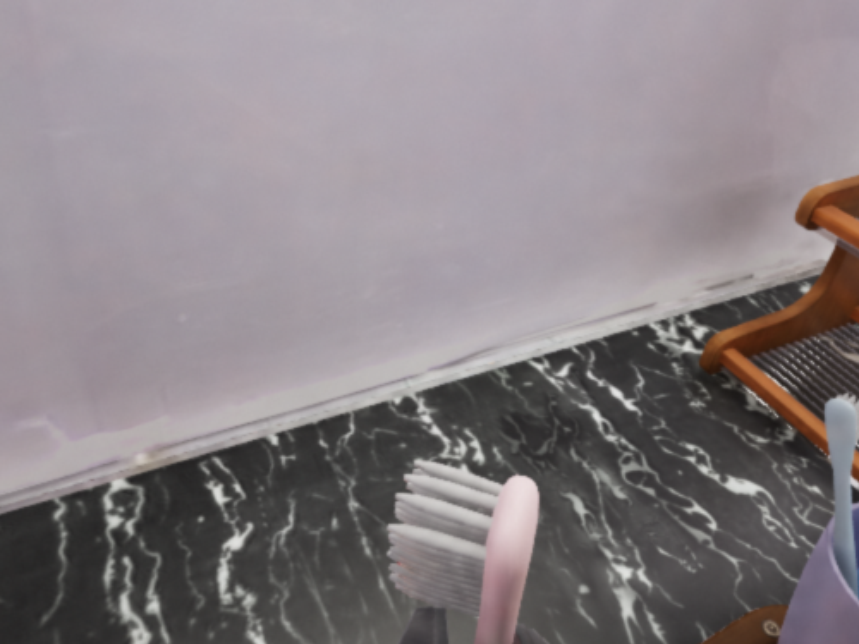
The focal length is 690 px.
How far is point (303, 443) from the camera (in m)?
0.50
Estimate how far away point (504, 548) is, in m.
0.07
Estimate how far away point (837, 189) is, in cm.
52.6
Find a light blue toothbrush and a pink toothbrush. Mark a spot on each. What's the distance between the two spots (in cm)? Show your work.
Light blue toothbrush: at (844, 445), depth ≈ 29.2 cm
Pink toothbrush: at (483, 529), depth ≈ 7.6 cm
Difference across the image ≈ 17.9 cm
Depth difference = 29.2 - 7.6 = 21.6 cm
Straight-line distance = sqrt(difference across the image^2 + depth difference^2) = sqrt(17.9^2 + 21.6^2) = 28.1 cm
